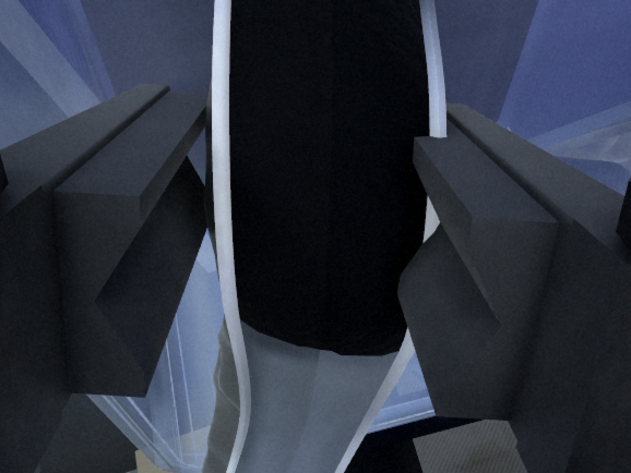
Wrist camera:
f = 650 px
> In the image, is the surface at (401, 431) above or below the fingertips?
In the image, the surface at (401, 431) is below the fingertips.
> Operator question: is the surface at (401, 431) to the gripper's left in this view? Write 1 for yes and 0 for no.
0
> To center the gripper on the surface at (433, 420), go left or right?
The surface at (433, 420)? right.
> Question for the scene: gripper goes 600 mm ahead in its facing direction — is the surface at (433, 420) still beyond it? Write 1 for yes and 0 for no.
0
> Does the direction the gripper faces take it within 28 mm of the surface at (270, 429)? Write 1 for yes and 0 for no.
0
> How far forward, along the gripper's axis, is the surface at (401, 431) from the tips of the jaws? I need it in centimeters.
23.1 cm from the fingertips.
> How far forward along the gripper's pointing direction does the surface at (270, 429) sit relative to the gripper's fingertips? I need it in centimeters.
Approximately 0.9 cm.
